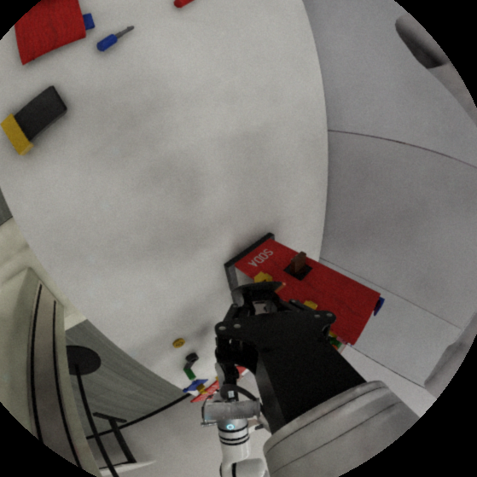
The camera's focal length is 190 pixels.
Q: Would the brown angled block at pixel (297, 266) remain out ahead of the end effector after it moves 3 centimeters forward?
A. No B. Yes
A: B
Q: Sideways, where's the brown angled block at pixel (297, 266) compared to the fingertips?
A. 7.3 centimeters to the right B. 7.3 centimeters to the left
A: A
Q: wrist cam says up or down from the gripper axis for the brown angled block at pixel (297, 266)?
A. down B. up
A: B
